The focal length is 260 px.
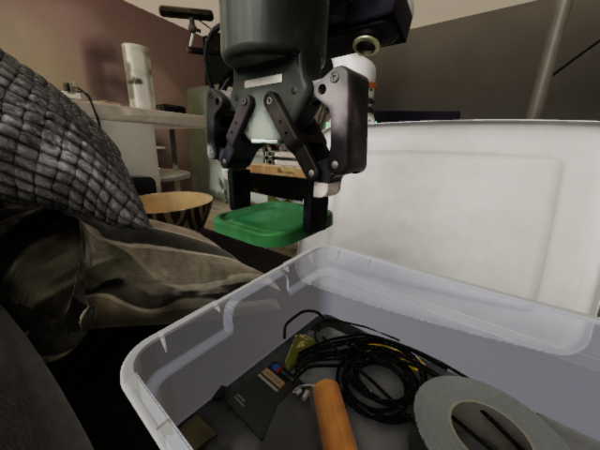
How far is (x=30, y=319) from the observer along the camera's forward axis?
0.297 meters

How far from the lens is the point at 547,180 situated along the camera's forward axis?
0.486 metres

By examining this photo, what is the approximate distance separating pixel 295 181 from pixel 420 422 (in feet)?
1.987

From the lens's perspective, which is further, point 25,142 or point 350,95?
point 25,142

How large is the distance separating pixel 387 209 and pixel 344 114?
1.612 ft

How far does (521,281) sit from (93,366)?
764 millimetres

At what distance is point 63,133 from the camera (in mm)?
244

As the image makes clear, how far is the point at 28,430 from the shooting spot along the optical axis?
0.136m

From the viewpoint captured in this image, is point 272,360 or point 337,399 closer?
point 337,399

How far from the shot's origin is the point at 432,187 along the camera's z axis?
1.859ft

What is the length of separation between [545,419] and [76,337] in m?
0.599

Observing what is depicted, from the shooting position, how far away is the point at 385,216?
608 mm

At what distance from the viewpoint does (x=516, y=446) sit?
11.61 inches

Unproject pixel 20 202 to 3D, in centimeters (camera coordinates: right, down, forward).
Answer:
(-25.3, -2.0, 23.8)

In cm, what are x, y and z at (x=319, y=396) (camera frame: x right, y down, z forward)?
(2.6, 23.0, 35.5)

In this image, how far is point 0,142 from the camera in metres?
0.210

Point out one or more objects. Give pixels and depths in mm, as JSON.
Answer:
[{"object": "wooden handle", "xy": [328, 404], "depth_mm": 338}]

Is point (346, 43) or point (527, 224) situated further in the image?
point (527, 224)
